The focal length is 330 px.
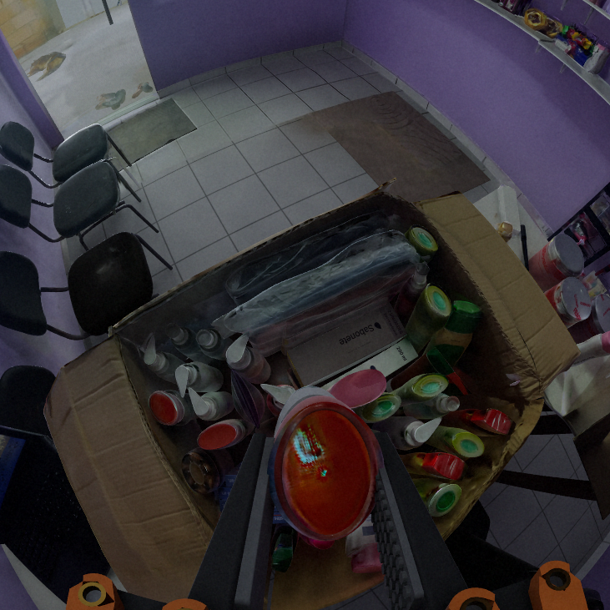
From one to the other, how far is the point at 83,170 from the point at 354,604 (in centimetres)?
262.6

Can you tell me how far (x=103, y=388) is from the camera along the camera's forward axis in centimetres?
31.9

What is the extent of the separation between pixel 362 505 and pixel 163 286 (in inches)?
70.14

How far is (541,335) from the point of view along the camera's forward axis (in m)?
0.38

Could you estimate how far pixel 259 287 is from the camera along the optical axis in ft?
1.33

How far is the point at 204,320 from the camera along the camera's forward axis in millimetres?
474

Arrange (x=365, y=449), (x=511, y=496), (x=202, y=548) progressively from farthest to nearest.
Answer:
(x=511, y=496) → (x=202, y=548) → (x=365, y=449)

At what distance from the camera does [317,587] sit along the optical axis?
0.28 metres

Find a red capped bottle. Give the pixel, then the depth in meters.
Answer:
(315, 446), 0.088 meters

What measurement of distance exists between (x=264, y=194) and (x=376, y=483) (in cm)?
196.7

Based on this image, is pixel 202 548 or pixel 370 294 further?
pixel 370 294

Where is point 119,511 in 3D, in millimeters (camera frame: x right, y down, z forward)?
(-234, 260, 312)

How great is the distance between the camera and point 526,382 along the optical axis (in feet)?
1.18

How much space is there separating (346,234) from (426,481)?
1.056 feet

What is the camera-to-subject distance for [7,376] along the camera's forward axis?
0.69 metres

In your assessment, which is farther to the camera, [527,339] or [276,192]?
[276,192]

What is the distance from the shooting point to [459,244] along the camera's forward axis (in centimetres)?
40.6

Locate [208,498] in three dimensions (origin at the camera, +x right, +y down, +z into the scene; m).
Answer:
(-0.121, 0.242, 0.350)
